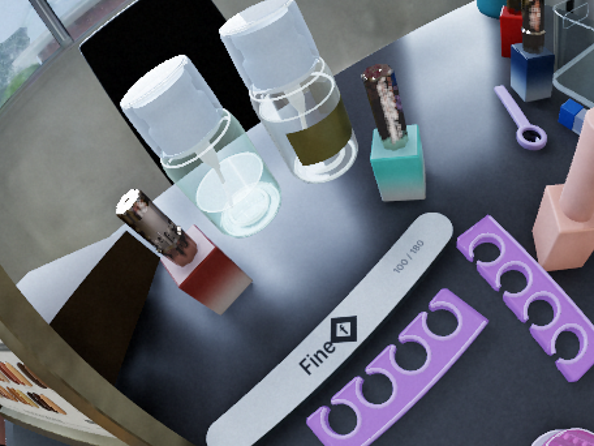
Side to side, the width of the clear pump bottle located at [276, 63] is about 0.050 metres.
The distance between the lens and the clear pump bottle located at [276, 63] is 0.155 metres.
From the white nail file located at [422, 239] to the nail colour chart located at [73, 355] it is 0.169 metres.
